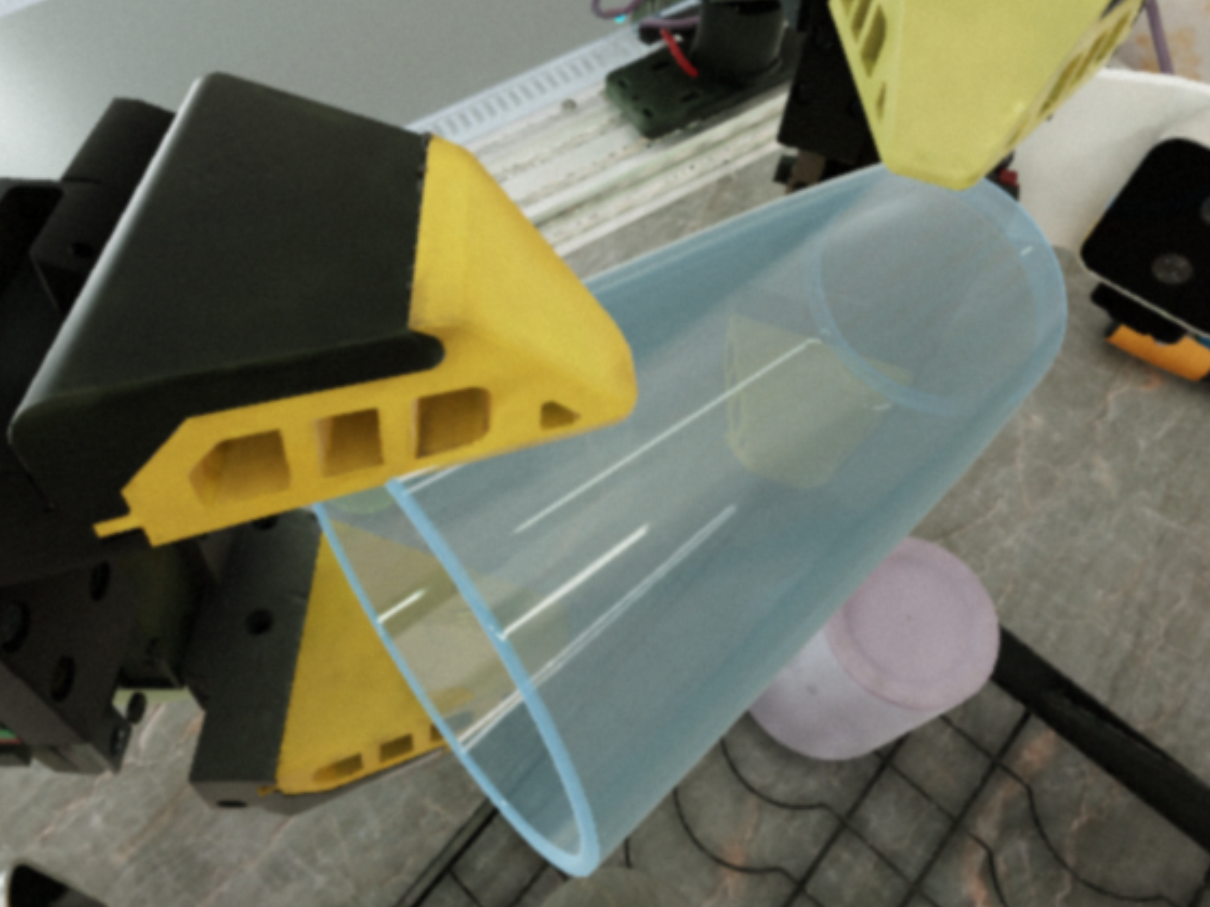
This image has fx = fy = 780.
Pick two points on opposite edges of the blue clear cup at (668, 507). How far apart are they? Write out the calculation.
Real size ≈ 15.3 cm
Opposite edges: (426, 710), (1023, 210)
Size in the image = √((1023 - 426)² + (710 - 210)²) = 779 px
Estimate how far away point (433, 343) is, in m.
0.080
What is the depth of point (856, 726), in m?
0.305
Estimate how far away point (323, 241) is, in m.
0.085
